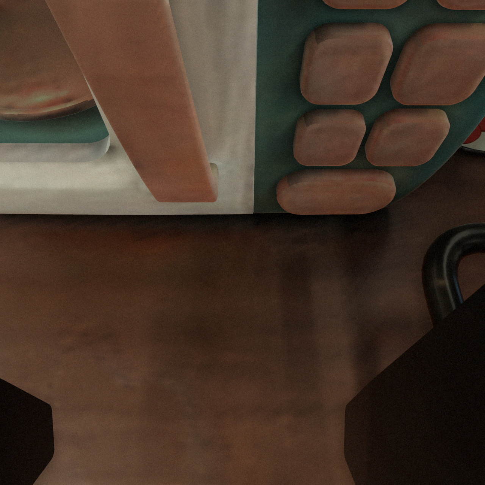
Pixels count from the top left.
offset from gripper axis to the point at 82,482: Left 36 millimetres / down 31 millimetres.
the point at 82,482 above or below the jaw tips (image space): Below.
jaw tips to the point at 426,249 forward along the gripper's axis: 62 millimetres.
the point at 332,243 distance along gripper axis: 64 millimetres.
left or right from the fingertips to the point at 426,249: Right.
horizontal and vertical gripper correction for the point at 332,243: Right 43 millimetres / up 33 millimetres.
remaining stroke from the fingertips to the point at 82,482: 22 millimetres.
